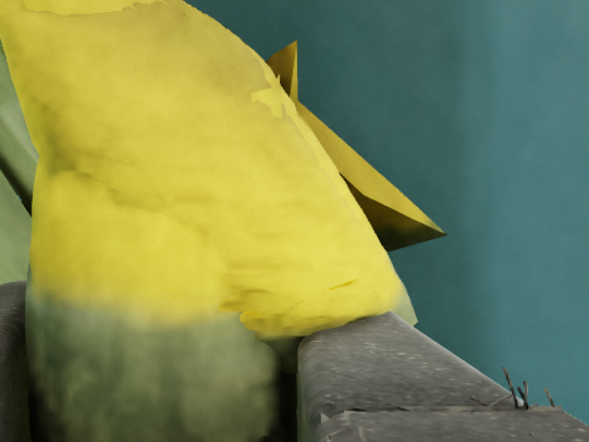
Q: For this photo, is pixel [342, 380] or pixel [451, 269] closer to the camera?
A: pixel [342, 380]
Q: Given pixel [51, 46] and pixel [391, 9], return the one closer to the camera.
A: pixel [51, 46]
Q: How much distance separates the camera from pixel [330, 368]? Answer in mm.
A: 53 millimeters
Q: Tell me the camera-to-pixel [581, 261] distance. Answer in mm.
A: 162 millimeters
